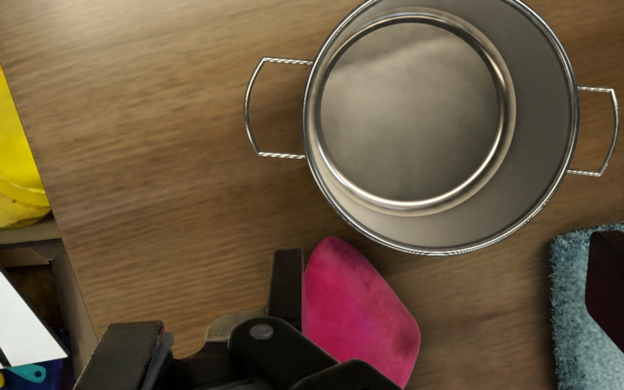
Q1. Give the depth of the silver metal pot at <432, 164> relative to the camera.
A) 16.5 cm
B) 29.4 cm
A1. B

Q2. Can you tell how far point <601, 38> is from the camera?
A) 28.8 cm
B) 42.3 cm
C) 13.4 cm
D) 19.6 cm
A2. A

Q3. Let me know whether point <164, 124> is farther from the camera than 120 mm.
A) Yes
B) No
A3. A

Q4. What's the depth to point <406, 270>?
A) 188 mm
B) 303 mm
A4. B

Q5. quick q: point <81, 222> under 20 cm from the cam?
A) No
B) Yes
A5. A

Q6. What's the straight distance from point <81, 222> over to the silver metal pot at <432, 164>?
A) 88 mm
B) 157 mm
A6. B

